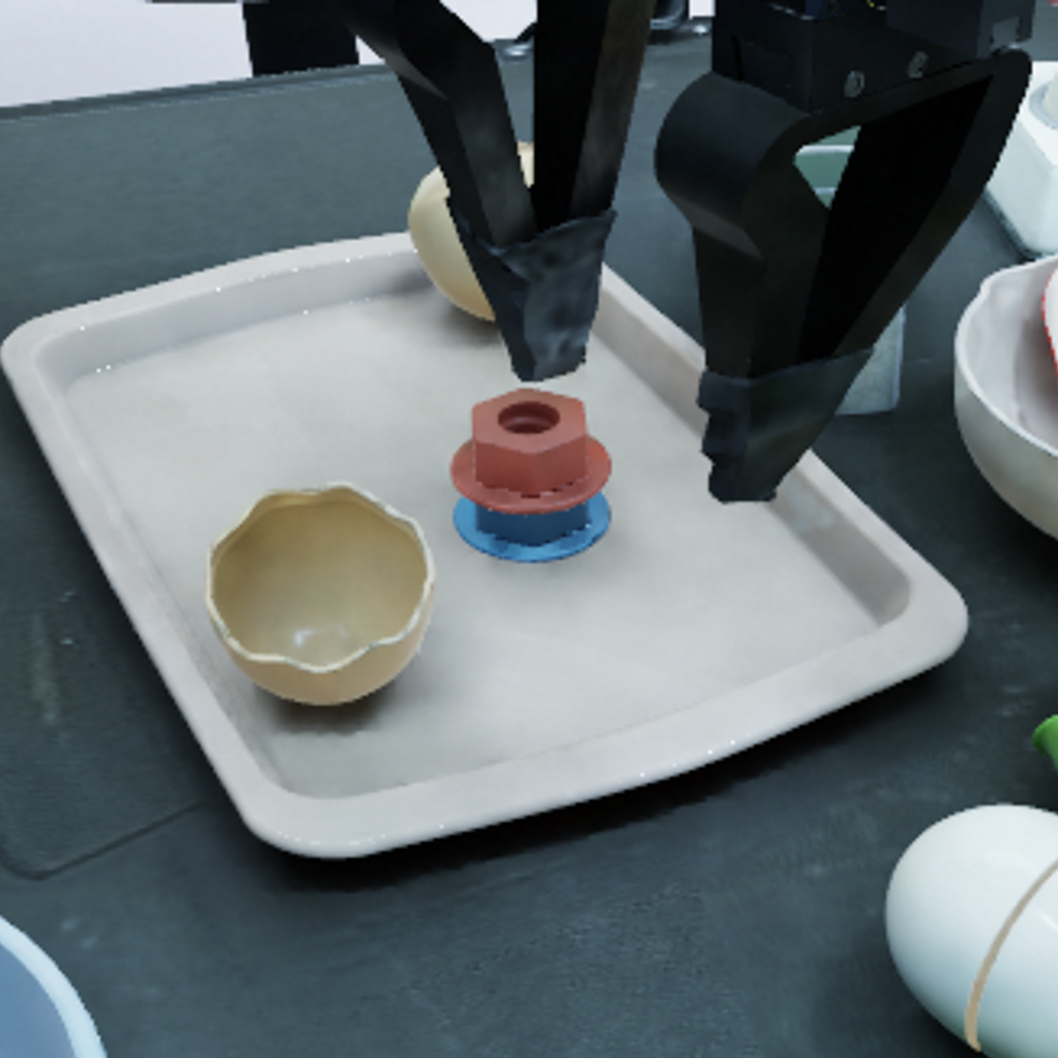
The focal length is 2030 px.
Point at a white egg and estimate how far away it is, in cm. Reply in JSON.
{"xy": [936, 897], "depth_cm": 31.1}
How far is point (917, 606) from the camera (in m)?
0.400
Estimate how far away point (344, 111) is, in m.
0.618
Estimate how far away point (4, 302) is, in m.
0.528
